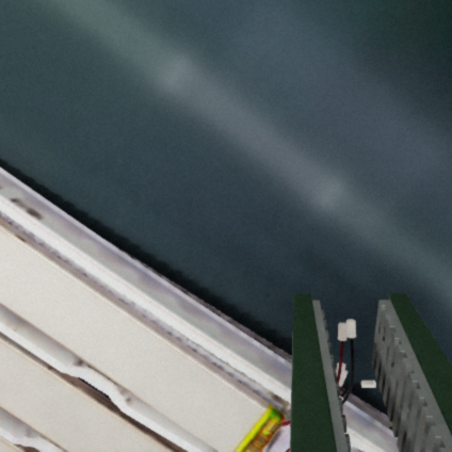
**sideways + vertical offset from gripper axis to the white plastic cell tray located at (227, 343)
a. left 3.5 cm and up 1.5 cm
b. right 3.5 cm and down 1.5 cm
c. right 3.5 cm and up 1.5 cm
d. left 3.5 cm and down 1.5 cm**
d.

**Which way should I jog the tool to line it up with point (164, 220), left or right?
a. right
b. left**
b.

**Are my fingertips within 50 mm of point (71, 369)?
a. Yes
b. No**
b.

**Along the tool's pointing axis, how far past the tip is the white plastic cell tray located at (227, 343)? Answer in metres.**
0.015 m

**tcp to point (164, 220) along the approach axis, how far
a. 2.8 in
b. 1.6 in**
b.

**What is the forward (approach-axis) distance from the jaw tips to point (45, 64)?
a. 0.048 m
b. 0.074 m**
a.

